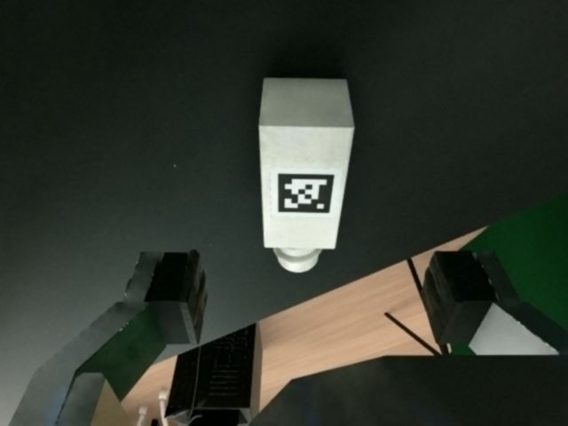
> Taking depth into account, what's the distance between the white table leg at x=304, y=164 and the spot at pixel x=114, y=35 (inches)? Tell me briefly.
3.1 inches or so.
> 8 inches — is the white table leg at x=304, y=164 closer than that to the camera?
Yes.
> What is the depth value of the spot at pixel x=127, y=169 (inches)? Tell me briefly.
That's 7.1 inches.
> Estimate the real-world distance between the spot at pixel x=480, y=160 and the spot at pixel x=92, y=209. Measure in inches. Tell me briefly.
Best guess: 7.1 inches.
> Can you tell how far the spot at pixel x=480, y=160 is from the camera (inches)? Tell me briefly.
That's 6.8 inches.
> Report the depth difference of the spot at pixel x=553, y=213 with respect to the spot at pixel x=92, y=209. Measure in inches. Tell me briefly.
33.9 inches.
> Find which of the spot at pixel x=350, y=28 and the spot at pixel x=106, y=261 lies farther from the camera. Tell me briefly.
The spot at pixel x=106, y=261 sits farther back.
> For this image, determine the depth of the spot at pixel x=114, y=35. Measure in inches. Tell me briefly.
About 5.4 inches from the camera.
